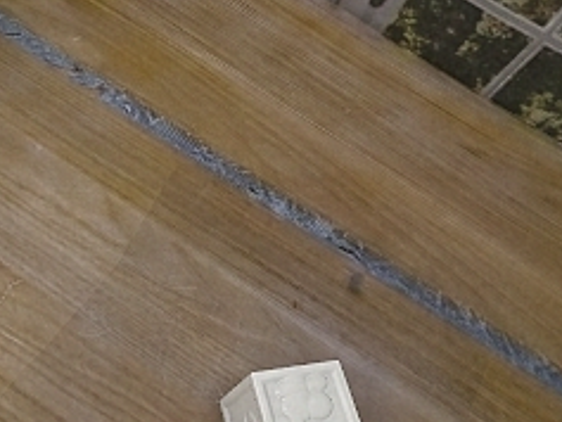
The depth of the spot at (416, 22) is 61.5 cm.
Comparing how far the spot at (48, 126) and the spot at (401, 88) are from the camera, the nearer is the spot at (48, 126).
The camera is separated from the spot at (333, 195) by 48.8 cm.
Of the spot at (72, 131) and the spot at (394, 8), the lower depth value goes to the spot at (72, 131).
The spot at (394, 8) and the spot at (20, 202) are 41.6 cm apart.
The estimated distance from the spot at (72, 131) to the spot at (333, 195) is 20.7 cm.
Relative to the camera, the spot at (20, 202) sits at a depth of 37.3 cm.
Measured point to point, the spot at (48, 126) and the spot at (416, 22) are 38.0 cm apart.
